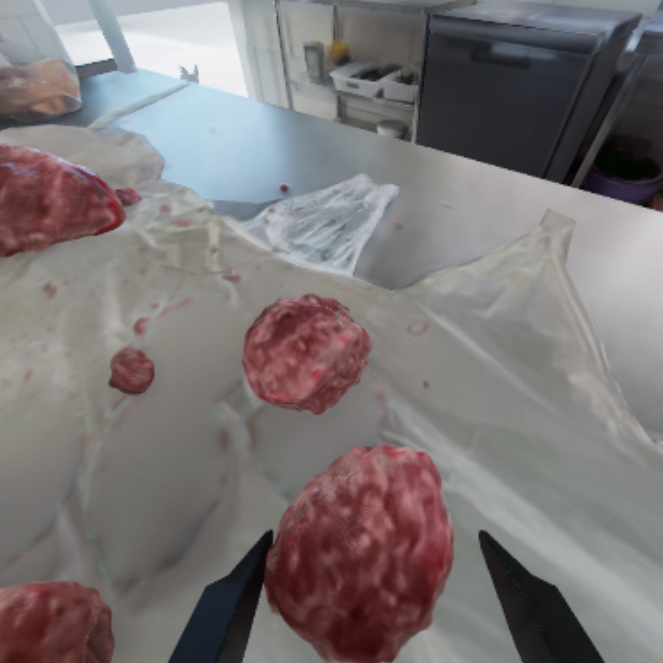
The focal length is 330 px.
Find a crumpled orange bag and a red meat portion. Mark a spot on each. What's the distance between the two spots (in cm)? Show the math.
Crumpled orange bag: at (6, 93), depth ≈ 51.9 cm
Red meat portion: at (346, 598), depth ≈ 11.2 cm
Gap across the image ≈ 67.6 cm
Depth gap = 51.9 − 11.2 = 40.7 cm
Straight-line distance = √(gap across the image² + depth gap²) = √(67.6² + 40.7²) = 78.9 cm
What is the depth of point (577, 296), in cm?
23.7
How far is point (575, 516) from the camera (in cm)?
17.0
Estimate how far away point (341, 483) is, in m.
0.14
